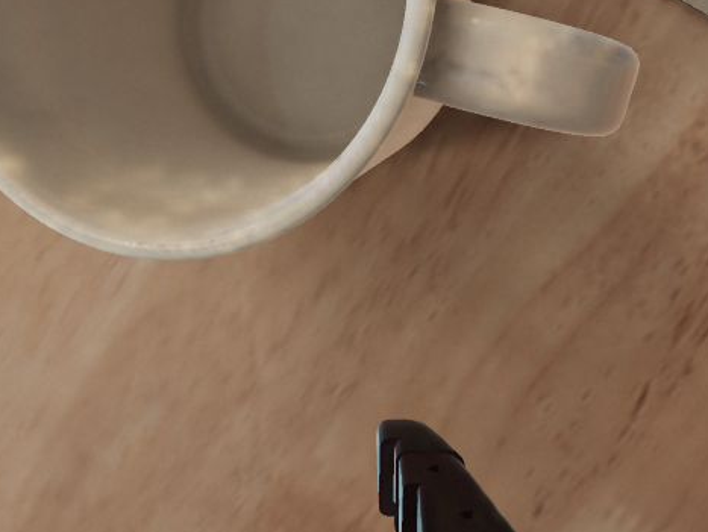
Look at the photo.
<question>The spot at (155,194) or the white mug at pixel (269,61), farther from camera?</question>
<answer>the white mug at pixel (269,61)</answer>
<question>How far is the white mug at pixel (269,61) located from the spot at (701,223)? Round it.</question>
<answer>4 inches</answer>
<question>How far into the scene is the spot at (363,499), counting from the camera? Round it.</question>
<answer>10 inches</answer>
<question>Give me the range from the camera to the spot at (613,67). Round it.</question>
<answer>6 inches</answer>
<question>How far is the spot at (378,250) located from the spot at (0,253)? Round it.</question>
<answer>4 inches</answer>
<question>Give me the depth of the spot at (378,250). Round it.</question>
<answer>10 inches</answer>
<question>Please report the distance between the lens and the spot at (558,352). Round it.</question>
<answer>10 inches</answer>
